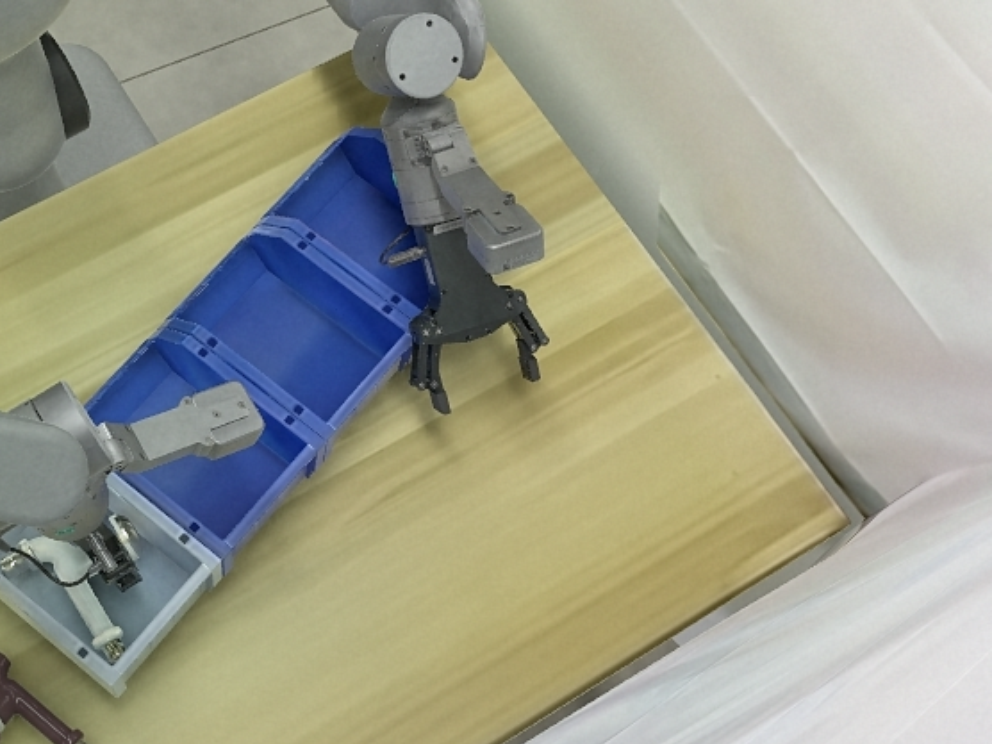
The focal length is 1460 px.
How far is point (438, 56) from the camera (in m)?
1.02
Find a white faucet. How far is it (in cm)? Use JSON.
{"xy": [81, 600], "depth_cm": 113.2}
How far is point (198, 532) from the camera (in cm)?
109.8
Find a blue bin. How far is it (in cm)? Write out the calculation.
Pixel: (318, 320)
Edges: (214, 268), (374, 396)
Apparent size = √((374 - 214)² + (396 - 268)²) = 205 px
Physical size ≈ 16.9 cm
Distance from the camera = focal length × physical size / apparent size = 1460 × 16.9 / 205 = 120.4 cm
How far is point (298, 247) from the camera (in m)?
1.18
